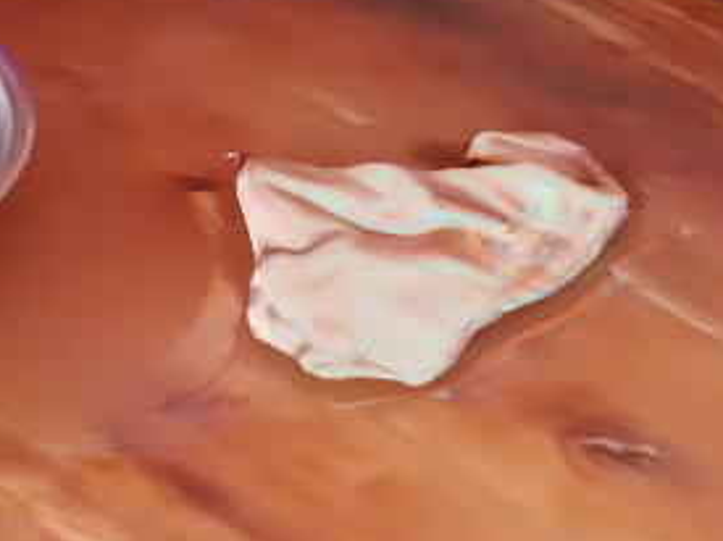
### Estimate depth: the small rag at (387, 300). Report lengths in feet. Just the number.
5.1

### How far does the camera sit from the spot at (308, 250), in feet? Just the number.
5.1

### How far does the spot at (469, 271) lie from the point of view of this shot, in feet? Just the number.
5.2

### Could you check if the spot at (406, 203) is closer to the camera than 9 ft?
Yes.

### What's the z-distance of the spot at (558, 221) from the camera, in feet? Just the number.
5.4

